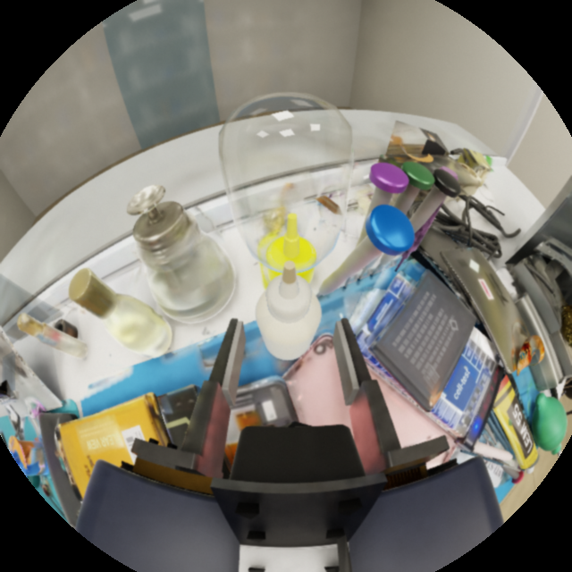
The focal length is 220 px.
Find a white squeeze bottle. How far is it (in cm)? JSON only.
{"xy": [298, 333], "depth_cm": 10.8}
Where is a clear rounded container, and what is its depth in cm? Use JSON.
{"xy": [288, 159], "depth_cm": 7.8}
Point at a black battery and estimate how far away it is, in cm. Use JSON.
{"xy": [417, 338], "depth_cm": 14.1}
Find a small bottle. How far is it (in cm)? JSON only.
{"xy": [71, 349], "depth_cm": 13.3}
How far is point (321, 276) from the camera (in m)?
0.198
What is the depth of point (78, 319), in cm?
17.2
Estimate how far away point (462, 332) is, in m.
0.139
